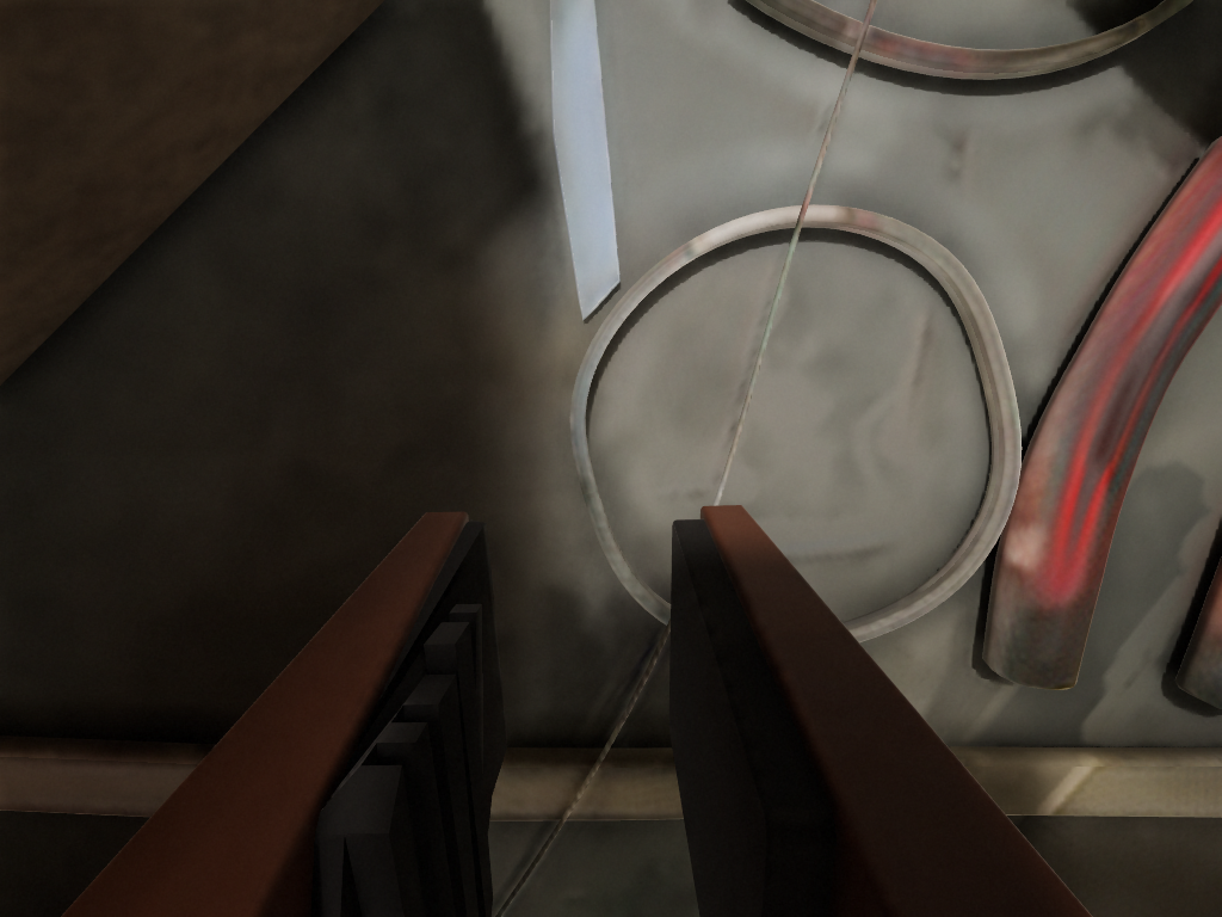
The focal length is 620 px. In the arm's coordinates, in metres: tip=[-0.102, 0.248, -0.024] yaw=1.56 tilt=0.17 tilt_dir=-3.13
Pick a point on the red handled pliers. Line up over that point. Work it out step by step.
Red handled pliers: at (1131, 375)
Going straight down, the gripper lands at: (593, 510)
Gap right in the picture ≈ 0.101 m
Gap up in the picture ≈ 0.025 m
Picture right, in the arm's axes = (cos(yaw), sin(yaw)) = (cos(1.56), sin(1.56)) = (0.011, 1.000)
Picture up, in the arm's axes = (-sin(yaw), cos(yaw)) = (-1.000, 0.011)
Move = gap right · picture right + gap up · picture up = 0.101 · (0.011, 1.000) + 0.025 · (-1.000, 0.011) = (-0.024, 0.101) m
Target = tip + move = (-0.102, 0.248) + (-0.024, 0.101) = (-0.126, 0.349) m
Length of the move = √((-0.024)² + 0.101²) = 0.104 m
Lined up before the move (within 0.02 m)? 0.104 ≥ 0.02, so no
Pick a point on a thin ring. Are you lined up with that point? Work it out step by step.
Thin ring: at (998, 371)
Going straight down, the gripper lands at: (593, 510)
Gap right in the picture ≈ 0.081 m
Gap up in the picture ≈ 0.027 m
Picture right, in the arm's axes = (cos(yaw), sin(yaw)) = (cos(1.56), sin(1.56)) = (0.011, 1.000)
Picture up, in the arm's axes = (-sin(yaw), cos(yaw)) = (-1.000, 0.011)
Move = gap right · picture right + gap up · picture up = 0.081 · (0.011, 1.000) + 0.027 · (-1.000, 0.011) = (-0.026, 0.081) m
Target = tip + move = (-0.102, 0.248) + (-0.026, 0.081) = (-0.128, 0.329) m
Length of the move = √((-0.026)² + 0.081²) = 0.085 m
Lined up (within 0.02 m)? 0.085 ≥ 0.02, so no
